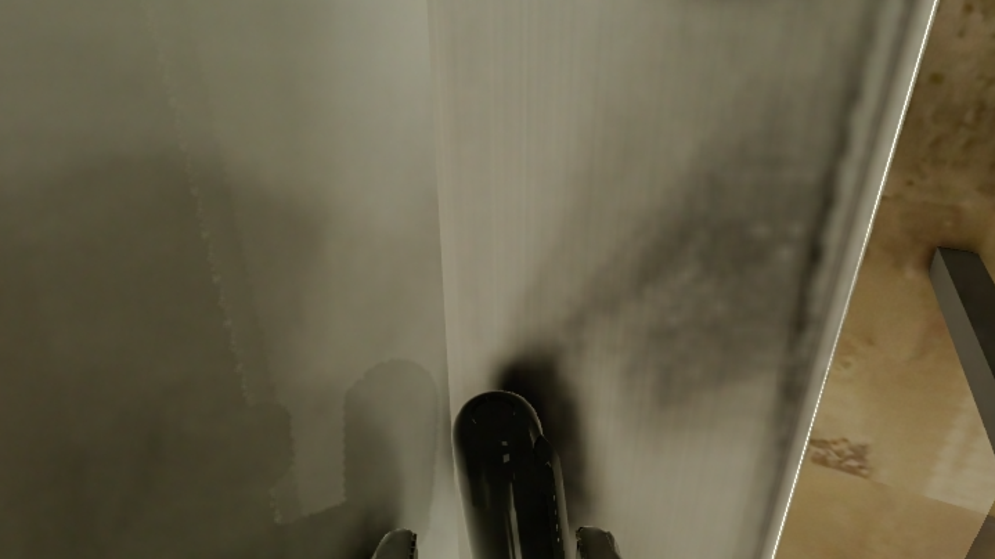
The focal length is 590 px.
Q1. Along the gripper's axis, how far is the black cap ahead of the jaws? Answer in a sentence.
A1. The remaining forward travel before the fingers are even with the black cap is 7 mm.

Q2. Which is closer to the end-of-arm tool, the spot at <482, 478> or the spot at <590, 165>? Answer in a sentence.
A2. Comparing distances from the fingertips to the spot at <482, 478> and to the spot at <590, 165>, the shorter one belongs to the spot at <482, 478>.

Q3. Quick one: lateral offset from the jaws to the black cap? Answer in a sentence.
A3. With respect to the gripper tips, the lateral displacement of the black cap is 2 mm right.

